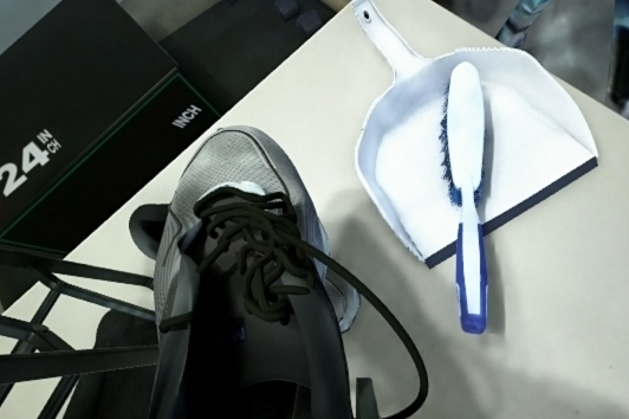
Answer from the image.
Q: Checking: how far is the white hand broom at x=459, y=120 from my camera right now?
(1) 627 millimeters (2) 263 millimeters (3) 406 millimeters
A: (3) 406 millimeters
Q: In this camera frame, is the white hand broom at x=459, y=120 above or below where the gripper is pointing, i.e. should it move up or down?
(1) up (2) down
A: (1) up
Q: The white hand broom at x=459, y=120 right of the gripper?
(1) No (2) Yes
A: (2) Yes
